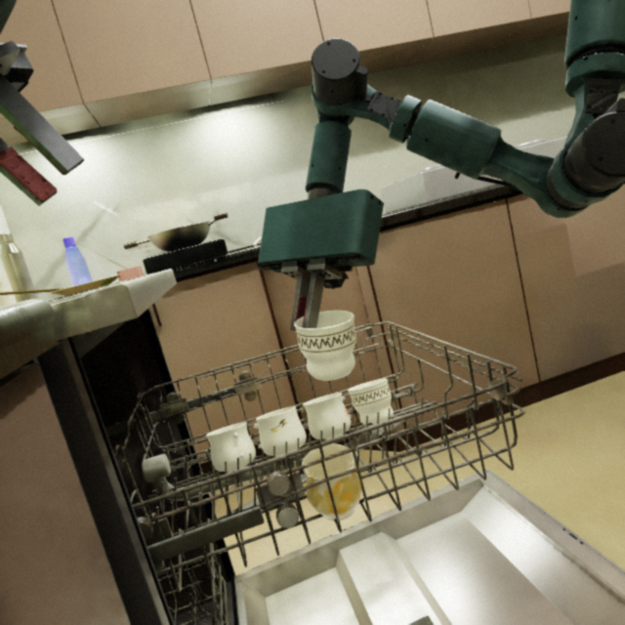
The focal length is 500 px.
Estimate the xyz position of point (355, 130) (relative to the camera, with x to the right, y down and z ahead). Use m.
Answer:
(0.198, -0.829, 2.274)

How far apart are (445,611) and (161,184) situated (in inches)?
72.99

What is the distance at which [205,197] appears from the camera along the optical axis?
7.082 ft

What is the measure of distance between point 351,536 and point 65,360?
2.829ft

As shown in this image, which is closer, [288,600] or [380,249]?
[288,600]

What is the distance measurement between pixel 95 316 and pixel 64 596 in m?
0.212

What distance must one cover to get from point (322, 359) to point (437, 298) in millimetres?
1301

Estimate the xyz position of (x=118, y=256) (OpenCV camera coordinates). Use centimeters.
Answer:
(-81.7, -23.7, 210.5)

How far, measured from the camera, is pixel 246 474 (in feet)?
2.522

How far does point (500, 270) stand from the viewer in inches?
71.36

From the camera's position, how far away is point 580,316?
1.912 meters

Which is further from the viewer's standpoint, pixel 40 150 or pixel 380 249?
pixel 380 249

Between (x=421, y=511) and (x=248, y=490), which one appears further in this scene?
(x=248, y=490)

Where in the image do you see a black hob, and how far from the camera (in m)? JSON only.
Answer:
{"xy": [192, 257], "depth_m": 1.806}

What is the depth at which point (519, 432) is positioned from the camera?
5.657 ft

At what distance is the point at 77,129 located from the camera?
1.991m

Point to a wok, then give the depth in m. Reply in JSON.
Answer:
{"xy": [198, 233], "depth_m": 1.940}

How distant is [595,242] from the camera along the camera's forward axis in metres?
1.894

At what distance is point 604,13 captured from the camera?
0.478 metres

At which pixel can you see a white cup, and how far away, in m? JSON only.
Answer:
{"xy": [337, 327], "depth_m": 0.529}
